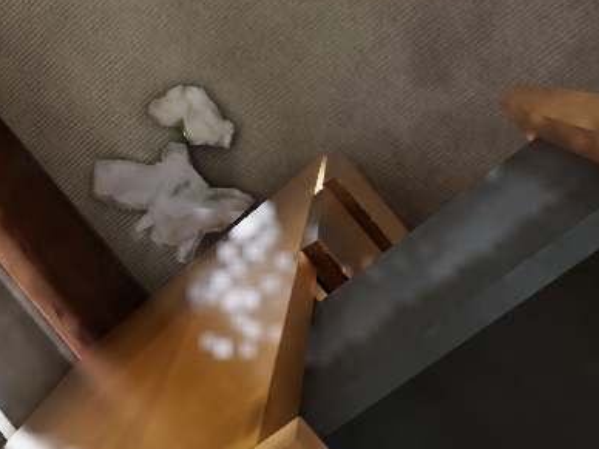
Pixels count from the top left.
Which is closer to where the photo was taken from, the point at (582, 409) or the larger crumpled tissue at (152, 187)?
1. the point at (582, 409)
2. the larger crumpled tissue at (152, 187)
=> 1
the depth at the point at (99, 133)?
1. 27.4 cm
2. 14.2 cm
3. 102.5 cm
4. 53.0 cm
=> 3
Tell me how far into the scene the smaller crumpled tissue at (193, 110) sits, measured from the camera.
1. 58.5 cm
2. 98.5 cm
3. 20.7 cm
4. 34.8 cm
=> 2
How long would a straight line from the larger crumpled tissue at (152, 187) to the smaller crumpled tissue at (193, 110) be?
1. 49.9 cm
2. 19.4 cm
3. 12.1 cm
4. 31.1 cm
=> 3
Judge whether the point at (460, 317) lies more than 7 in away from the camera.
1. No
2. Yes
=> 2
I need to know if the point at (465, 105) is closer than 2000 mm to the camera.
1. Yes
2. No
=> 1
